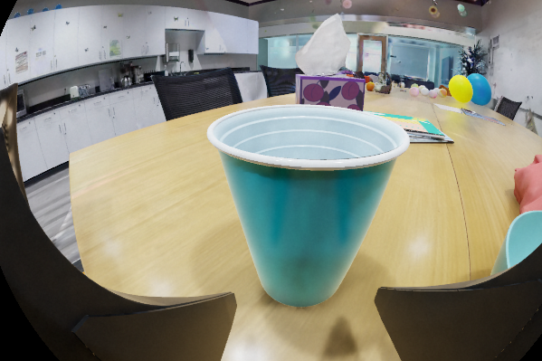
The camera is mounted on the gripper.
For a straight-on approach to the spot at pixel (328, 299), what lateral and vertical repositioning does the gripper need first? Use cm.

1.8 to the right, 3.3 down

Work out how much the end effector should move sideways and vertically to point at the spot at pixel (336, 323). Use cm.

2.1 to the right, 3.7 down

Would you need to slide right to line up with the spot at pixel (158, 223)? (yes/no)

No

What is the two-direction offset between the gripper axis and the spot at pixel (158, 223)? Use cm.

14.8 to the left, 1.7 down

